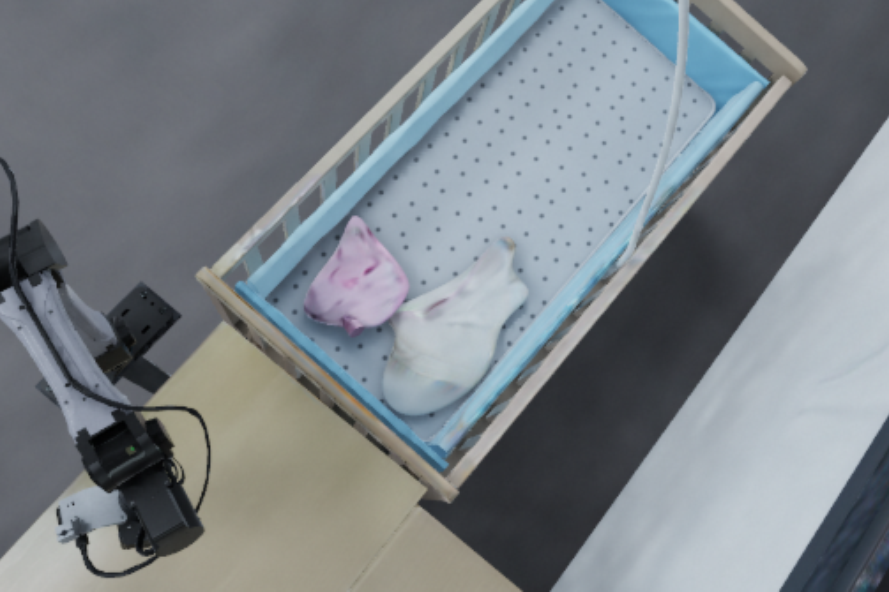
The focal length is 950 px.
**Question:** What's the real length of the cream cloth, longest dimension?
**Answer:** 0.31 m

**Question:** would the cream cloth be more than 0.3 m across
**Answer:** No

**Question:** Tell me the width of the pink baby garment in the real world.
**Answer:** 0.15 m

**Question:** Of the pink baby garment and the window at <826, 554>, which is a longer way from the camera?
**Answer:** The pink baby garment

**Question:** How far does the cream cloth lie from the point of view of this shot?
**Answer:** 1.72 m

